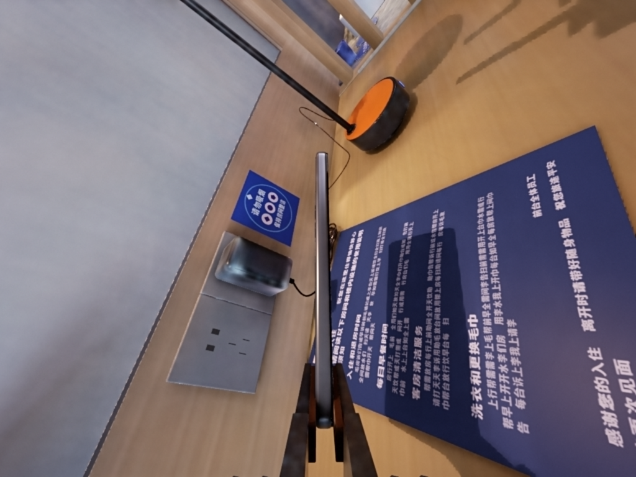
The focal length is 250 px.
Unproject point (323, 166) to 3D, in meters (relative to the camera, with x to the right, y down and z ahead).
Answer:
(0.004, -0.049, 0.169)

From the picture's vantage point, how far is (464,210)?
0.735ft

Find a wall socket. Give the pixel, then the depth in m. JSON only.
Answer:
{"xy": [194, 365], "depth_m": 0.242}

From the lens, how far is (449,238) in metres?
0.22

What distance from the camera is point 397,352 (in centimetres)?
21.9

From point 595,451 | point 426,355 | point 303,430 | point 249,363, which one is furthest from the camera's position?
point 249,363

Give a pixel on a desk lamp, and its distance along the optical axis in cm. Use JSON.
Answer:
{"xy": [388, 105], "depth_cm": 33.8}

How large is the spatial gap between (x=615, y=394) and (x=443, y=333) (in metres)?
0.09

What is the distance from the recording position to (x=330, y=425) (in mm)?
112

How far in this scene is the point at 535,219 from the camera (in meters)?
0.17

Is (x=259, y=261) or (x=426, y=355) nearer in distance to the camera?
(x=426, y=355)

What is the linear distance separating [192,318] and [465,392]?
24.4cm

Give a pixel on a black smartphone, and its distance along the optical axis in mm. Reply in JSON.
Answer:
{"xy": [325, 393], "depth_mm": 115}

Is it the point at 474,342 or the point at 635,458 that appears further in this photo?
the point at 474,342

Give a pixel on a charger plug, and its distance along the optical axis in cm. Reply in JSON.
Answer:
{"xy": [273, 269], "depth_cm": 28.2}

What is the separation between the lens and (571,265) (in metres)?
0.15

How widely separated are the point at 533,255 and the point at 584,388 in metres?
0.08

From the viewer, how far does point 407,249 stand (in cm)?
25.9

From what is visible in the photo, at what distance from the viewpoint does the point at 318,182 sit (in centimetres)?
16.4

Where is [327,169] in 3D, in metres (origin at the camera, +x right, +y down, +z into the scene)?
(0.006, -0.046, 0.168)

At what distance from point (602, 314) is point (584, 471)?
2.94 inches
